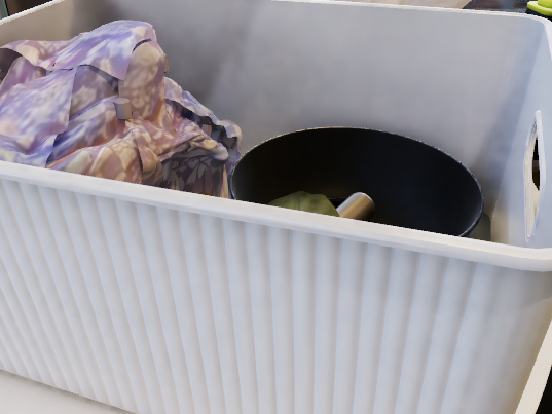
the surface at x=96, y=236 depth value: 24.1 cm
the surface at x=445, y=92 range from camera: 44.3 cm
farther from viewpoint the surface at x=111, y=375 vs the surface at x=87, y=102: the surface at x=87, y=102
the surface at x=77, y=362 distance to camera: 30.7 cm
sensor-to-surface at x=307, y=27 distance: 45.4 cm
